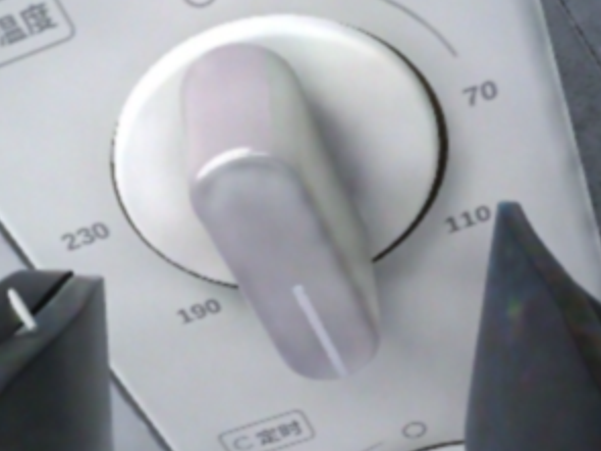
What's the z-distance of the spot at x=60, y=333 from the camera? Tell me briefly.
Answer:
0.065 metres from the camera.
How much farther into the scene does the spot at x=512, y=27 lie than the spot at x=41, y=298? Answer in a sentence.
Answer:
Depth difference is 0.033 metres.
what is distance of the spot at x=518, y=354 to the camera
Tell me briefly.
Answer:
0.071 metres, roughly.
distance camera the spot at x=276, y=256
Tell me briefly.
Answer:
Depth: 0.096 metres.
